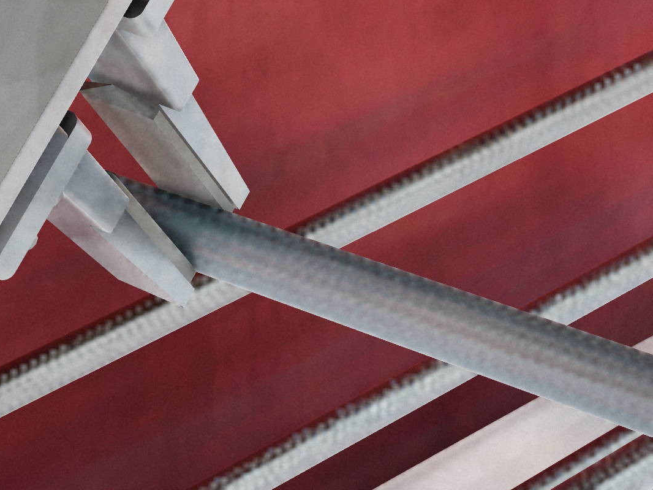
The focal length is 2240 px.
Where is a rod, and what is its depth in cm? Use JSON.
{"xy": [537, 361], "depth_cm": 36.1}
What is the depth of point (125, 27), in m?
0.35
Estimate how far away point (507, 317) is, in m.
0.37
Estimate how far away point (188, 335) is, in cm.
87.6
